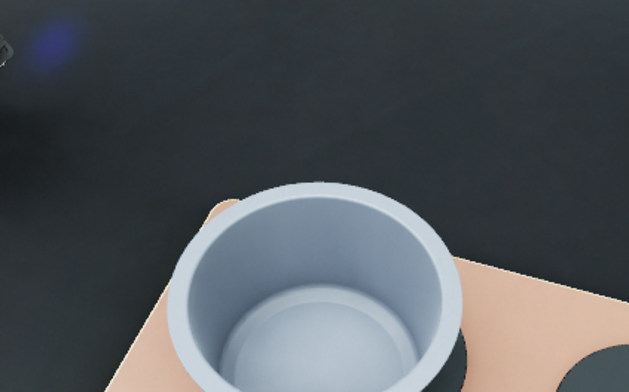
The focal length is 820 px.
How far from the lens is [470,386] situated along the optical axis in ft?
1.36

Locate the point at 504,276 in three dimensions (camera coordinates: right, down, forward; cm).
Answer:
(10.7, 4.6, 45.9)

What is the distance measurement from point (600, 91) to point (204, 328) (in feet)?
1.14

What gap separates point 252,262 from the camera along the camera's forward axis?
41.4 cm

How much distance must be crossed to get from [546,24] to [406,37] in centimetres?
11.1

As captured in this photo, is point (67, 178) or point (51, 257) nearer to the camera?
point (51, 257)

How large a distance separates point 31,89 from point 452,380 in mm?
368

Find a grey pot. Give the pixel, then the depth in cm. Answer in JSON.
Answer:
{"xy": [332, 364], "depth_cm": 41.7}

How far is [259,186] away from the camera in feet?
1.72

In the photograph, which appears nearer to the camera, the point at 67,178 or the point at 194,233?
the point at 194,233

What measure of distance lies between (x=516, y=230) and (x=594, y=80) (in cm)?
16.1

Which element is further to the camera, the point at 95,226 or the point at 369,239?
the point at 95,226

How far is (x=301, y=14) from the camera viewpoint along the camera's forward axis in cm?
64.7

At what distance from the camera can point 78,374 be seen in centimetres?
43.4

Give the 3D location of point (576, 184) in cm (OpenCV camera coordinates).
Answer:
(16.7, -0.7, 51.9)

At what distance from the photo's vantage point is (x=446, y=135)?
551mm

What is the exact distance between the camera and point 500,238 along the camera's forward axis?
0.49 metres

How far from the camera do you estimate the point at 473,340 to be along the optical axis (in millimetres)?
431
